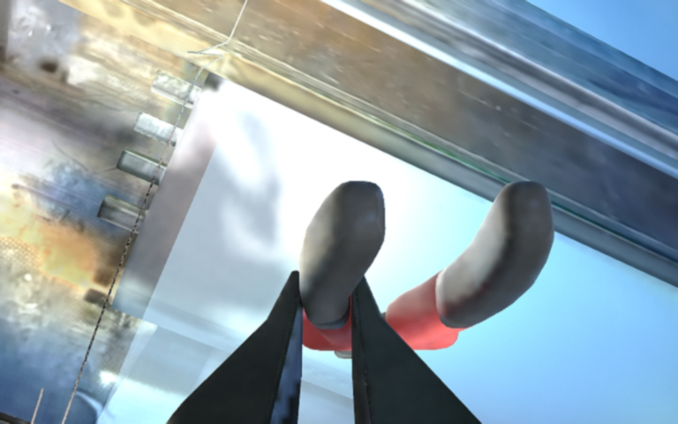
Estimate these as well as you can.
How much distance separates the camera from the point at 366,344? approximately 6.4 in
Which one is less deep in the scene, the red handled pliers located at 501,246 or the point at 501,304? the red handled pliers located at 501,246
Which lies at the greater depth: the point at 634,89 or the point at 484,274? the point at 634,89
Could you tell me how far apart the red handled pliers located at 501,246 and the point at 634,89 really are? approximately 21.1 in
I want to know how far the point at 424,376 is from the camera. approximately 5.9 in
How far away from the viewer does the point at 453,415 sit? approximately 5.4 in
